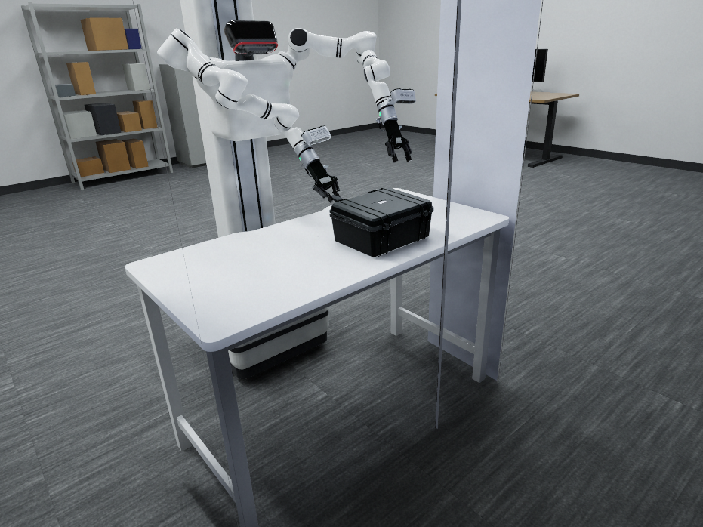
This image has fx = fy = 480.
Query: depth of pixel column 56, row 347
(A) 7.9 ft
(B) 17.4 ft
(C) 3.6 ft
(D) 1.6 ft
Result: (A)
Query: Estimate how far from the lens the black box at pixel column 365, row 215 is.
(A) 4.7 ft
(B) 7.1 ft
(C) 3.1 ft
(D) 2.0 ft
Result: (A)
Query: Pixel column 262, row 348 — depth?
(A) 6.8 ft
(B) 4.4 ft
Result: (A)
